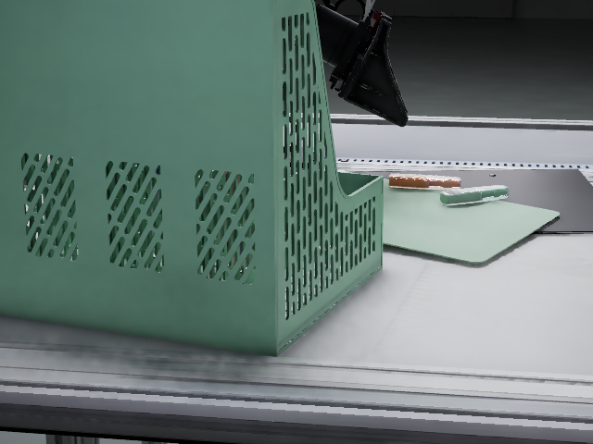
Q1. Say which is nearer to the lens: the green highlighter pen near (454,199) or the green file rack near (221,84). Answer in a sentence.
A1. Comparing how far the green highlighter pen near (454,199) and the green file rack near (221,84) are from the camera, the nearer is the green file rack.

Q2. Who's closer to the camera, the green clipboard folder near (455,233) or the spot at pixel (582,335)? Answer in a sentence.
A2. Comparing how far the green clipboard folder near (455,233) and the spot at pixel (582,335) are from the camera, the nearer is the spot at pixel (582,335).

Q3. Depth estimate for the spot at pixel (57,155), please. Answer in a sentence.
A3. From where the picture was taken, the spot at pixel (57,155) is about 94.6 centimeters away.

Q4. From the camera, how far is the spot at pixel (361,382)? Tell me briefly.
A4. The depth of the spot at pixel (361,382) is 86.2 centimeters.

Q5. which is deeper the orange highlighter pen near (421,181) or the spot at pixel (255,146)
Answer in a sentence.
A5. Measured from the camera, the farther of the orange highlighter pen near (421,181) and the spot at pixel (255,146) is the orange highlighter pen near (421,181).

Q6. Looking at this photo, what's the depth of the spot at pixel (496,215)? Tell me briefly.
A6. The spot at pixel (496,215) sits 129.6 centimeters from the camera.

